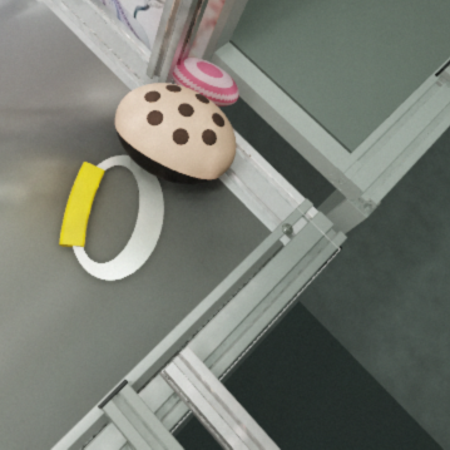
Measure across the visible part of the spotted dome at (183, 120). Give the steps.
Physical span ≈ 11.7 cm
Edge pixels: (115, 117), (230, 123)
Span in pixels = sqrt((230 - 115)^2 + (123 - 117)^2) = 115 px
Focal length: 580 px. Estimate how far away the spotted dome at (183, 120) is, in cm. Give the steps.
Distance = focal length * physical span / span in pixels = 580 * 11.7 / 115 = 59.0 cm
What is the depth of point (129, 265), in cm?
56.2
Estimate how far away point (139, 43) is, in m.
0.694
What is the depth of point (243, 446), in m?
0.482
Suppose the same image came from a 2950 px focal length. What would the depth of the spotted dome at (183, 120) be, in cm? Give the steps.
Distance = focal length * physical span / span in pixels = 2950 * 11.7 / 115 = 300.1 cm
